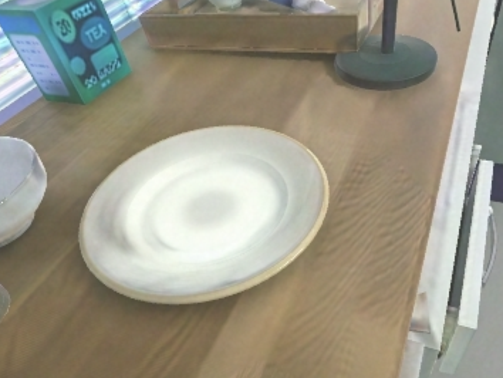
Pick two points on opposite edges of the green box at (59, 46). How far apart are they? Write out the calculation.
Real span ≈ 13.9 cm
Endpoints: (23, 63), (110, 23)
Apparent span = sqrt((110 - 23)^2 + (63 - 23)^2) = 96 px
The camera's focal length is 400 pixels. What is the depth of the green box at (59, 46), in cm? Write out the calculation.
Depth = focal length * real span / apparent span = 400 * 13.9 / 96 = 57.9 cm
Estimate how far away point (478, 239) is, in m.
0.472
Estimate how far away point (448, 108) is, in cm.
53.1
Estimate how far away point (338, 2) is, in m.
0.756
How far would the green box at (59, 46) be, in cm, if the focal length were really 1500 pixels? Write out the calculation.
Depth = focal length * real span / apparent span = 1500 * 13.9 / 96 = 217.2 cm
